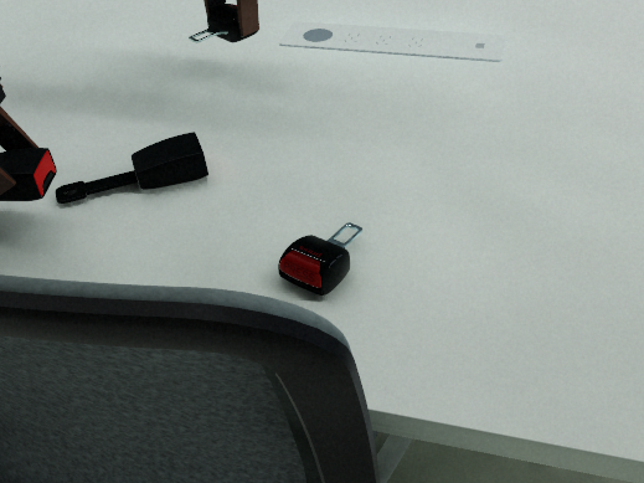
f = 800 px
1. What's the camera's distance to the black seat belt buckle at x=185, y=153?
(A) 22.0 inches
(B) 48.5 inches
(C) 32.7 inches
C
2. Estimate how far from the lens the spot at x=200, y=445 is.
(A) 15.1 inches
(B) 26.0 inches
B
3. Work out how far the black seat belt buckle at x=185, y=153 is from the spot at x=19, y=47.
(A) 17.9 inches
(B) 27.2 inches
A
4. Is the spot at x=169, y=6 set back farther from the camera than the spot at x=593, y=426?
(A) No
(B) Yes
B
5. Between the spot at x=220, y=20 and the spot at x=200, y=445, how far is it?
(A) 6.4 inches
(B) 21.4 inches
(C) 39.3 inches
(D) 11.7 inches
B
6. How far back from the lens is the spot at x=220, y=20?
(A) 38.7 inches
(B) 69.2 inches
A
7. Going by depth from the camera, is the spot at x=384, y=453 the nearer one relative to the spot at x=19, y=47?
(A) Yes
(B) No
A
